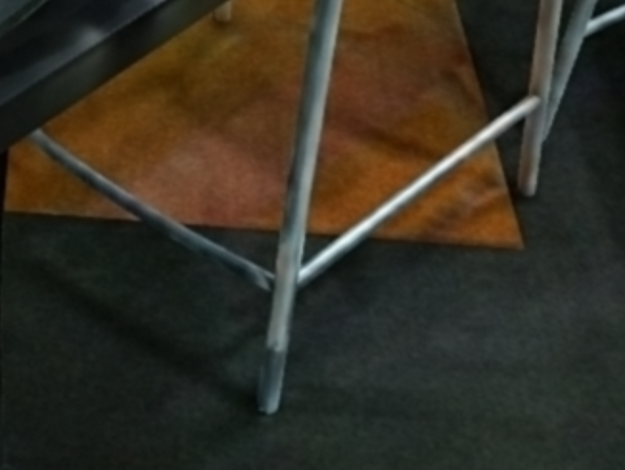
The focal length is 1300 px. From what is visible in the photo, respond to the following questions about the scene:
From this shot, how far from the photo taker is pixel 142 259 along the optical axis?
137.2 centimetres

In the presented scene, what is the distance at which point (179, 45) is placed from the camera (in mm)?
1674

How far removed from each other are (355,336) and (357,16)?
60.4cm

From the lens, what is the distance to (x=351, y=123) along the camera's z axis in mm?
1603

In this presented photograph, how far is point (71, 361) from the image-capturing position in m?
1.25

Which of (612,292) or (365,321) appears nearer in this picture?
(365,321)

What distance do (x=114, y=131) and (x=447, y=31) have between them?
52.0 cm

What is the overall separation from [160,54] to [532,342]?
61.0 cm

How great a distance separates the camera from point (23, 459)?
1.16m

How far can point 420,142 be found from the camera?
159.5 centimetres

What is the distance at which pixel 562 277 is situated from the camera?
4.767ft

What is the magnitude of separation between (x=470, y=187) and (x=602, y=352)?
0.27m

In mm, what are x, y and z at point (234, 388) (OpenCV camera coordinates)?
(-75, 148, 1260)

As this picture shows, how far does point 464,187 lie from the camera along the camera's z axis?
60.78 inches

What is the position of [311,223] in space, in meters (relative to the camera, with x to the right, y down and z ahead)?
(-0.001, -0.013, 1.455)

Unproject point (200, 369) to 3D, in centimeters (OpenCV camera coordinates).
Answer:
(-11.0, 13.1, 127.1)

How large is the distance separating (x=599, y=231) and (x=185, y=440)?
58.0cm

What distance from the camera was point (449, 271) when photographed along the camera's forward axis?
1432mm

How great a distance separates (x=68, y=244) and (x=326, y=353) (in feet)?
0.98
